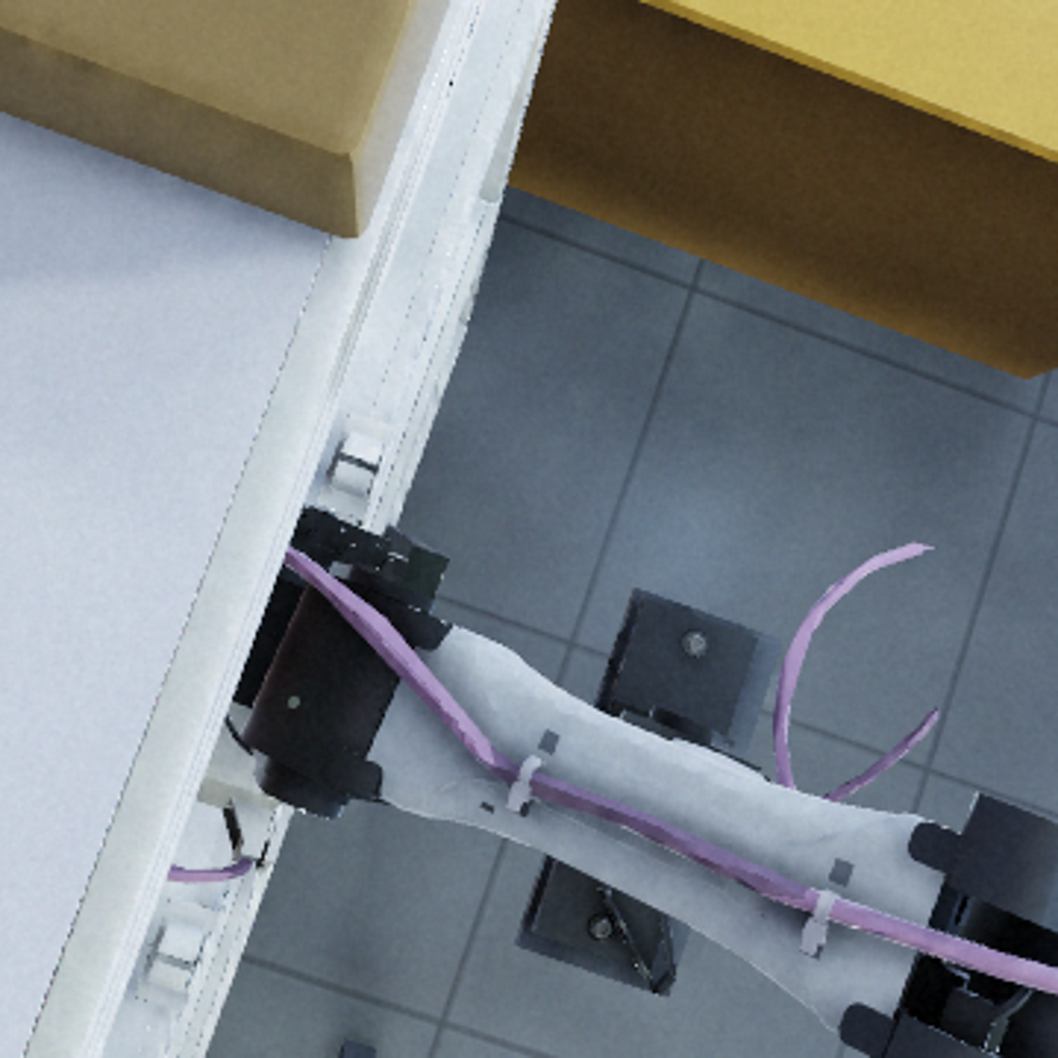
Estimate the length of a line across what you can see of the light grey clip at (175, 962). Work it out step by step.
True size ≈ 6.0 cm
Edge pixels: (160, 1005), (197, 905)
Size in the image = √((197 − 160)² + (1005 − 905)²) = 107 px
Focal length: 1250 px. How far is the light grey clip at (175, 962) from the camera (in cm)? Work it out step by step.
Depth = focal length × true size / size in the image = 1250 × 6.0 / 107 = 70.1 cm
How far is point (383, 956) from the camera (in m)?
1.99
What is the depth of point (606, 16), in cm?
148.3
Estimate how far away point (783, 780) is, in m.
0.59
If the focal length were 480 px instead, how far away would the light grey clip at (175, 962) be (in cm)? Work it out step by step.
Depth = focal length × true size / size in the image = 480 × 6.0 / 107 = 26.9 cm
